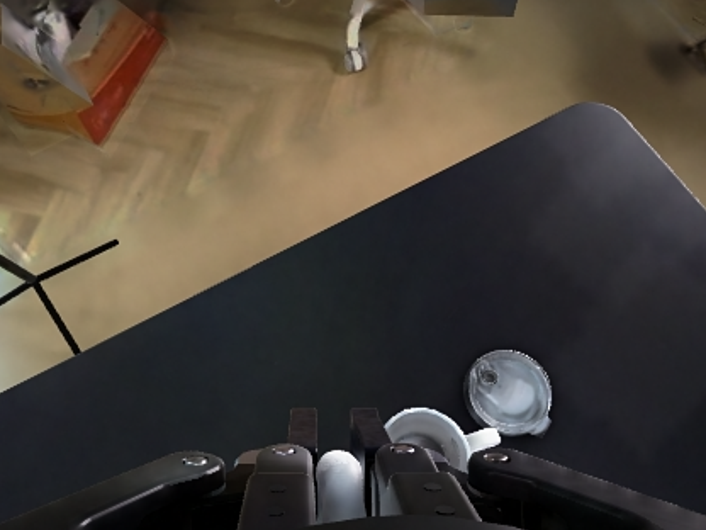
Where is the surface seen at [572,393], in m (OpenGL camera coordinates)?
(0.240, -0.141, -0.731)

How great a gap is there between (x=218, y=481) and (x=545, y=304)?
0.689 metres

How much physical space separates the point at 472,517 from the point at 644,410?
2.297 ft

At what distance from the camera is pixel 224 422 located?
735mm

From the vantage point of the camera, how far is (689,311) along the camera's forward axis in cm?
75.8

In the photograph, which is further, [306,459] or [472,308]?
[472,308]

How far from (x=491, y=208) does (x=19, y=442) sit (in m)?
0.642

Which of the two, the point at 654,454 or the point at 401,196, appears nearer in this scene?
the point at 654,454

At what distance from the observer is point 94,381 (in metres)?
0.758

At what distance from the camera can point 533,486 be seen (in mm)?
123

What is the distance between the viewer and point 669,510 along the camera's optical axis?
11.1cm

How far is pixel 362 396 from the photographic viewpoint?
0.739 m

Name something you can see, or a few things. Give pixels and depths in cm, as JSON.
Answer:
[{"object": "grey round lid", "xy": [511, 391], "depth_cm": 72.5}]

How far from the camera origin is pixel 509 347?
29.62 inches

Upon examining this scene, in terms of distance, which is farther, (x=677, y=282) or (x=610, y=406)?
(x=677, y=282)

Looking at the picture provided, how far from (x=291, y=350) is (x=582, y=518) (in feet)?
2.161

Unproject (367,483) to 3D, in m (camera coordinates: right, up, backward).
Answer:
(0.003, -0.049, -0.146)

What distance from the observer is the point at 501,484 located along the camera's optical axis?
12.7cm
